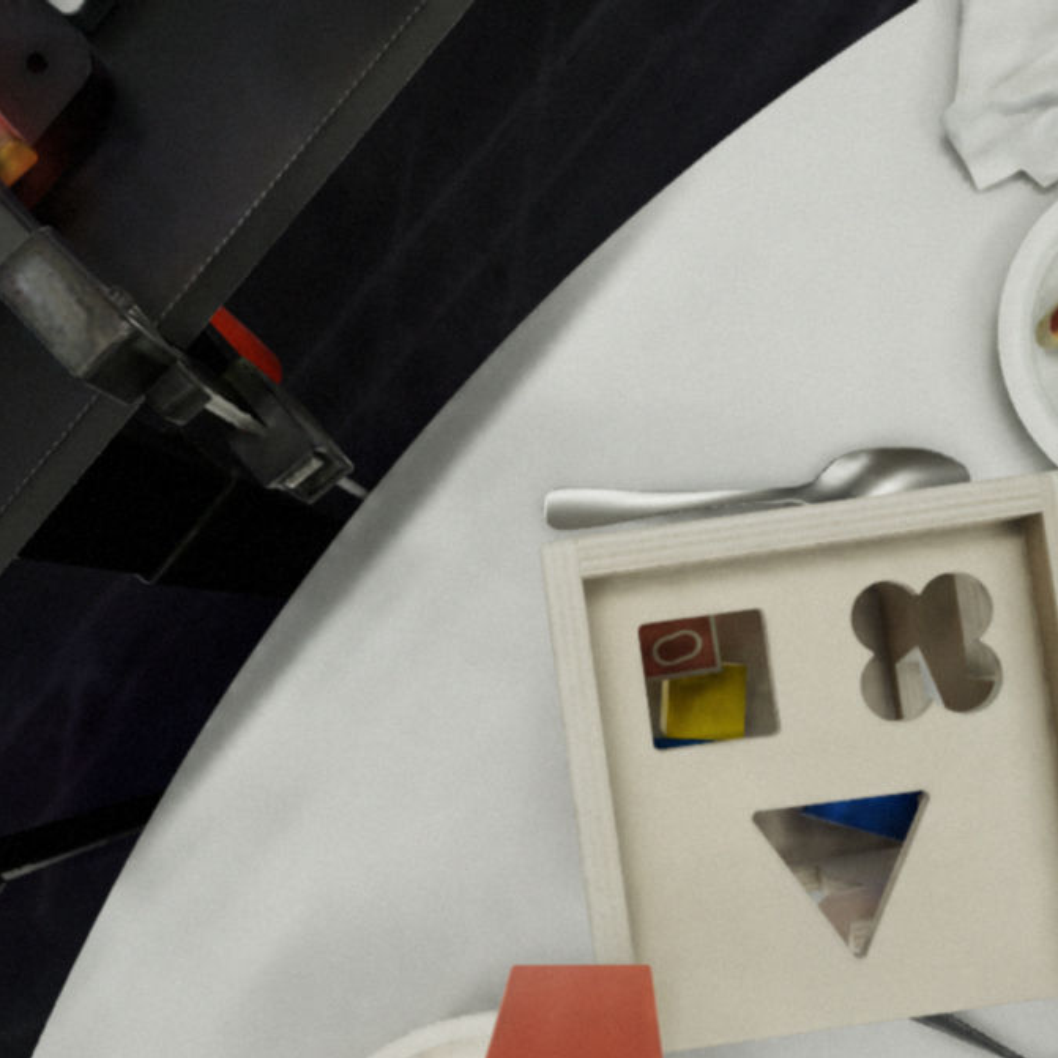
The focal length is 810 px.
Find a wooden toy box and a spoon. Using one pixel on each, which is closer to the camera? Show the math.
Wooden toy box: pixel (1000, 623), depth ≈ 22.0 cm
Spoon: pixel (560, 505), depth ≈ 34.8 cm
Compare the depths: 22.0 < 34.8
Answer: wooden toy box
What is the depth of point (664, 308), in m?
0.355
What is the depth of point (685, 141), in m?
1.126
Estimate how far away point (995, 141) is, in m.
0.345
